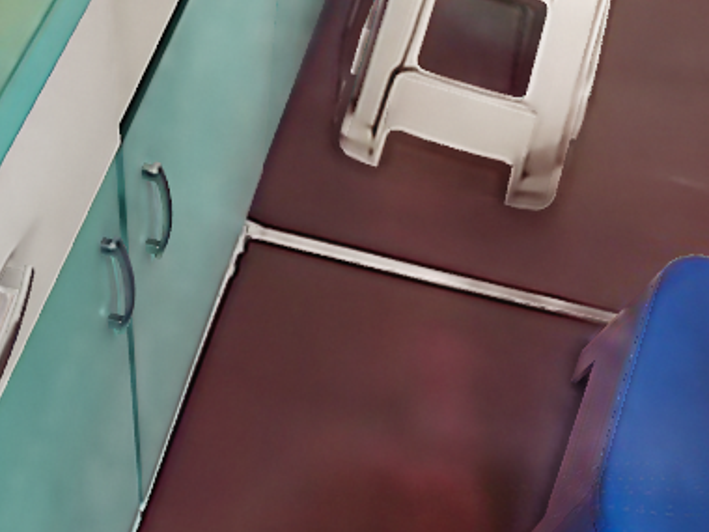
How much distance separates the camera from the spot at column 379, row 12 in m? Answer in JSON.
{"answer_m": 1.59}
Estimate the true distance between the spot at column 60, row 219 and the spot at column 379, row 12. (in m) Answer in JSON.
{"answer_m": 0.90}
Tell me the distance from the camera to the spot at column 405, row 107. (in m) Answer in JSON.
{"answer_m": 1.65}
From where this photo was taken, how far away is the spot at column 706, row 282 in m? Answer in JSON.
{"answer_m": 1.37}
